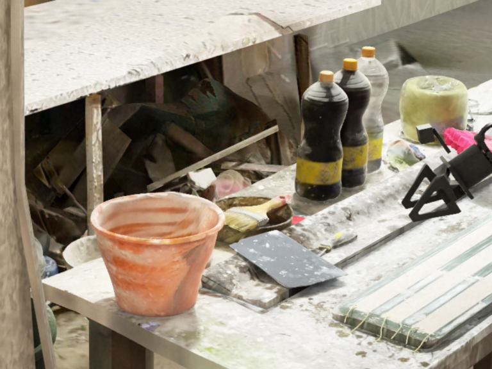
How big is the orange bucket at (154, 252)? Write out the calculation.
Physical span ≈ 19.6 cm
Edges: (102, 258), (212, 251)
Apparent span = √((212 - 102)² + (258 - 251)²) = 110 px
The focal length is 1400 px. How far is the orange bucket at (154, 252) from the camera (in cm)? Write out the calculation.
Distance = focal length × physical span / apparent span = 1400 × 19.6 / 110 = 249.5 cm
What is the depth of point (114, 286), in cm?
252.2
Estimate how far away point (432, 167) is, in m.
3.233
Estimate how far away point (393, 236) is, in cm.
289.1
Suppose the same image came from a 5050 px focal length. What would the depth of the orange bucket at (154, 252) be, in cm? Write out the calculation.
Distance = focal length × physical span / apparent span = 5050 × 19.6 / 110 = 899.8 cm
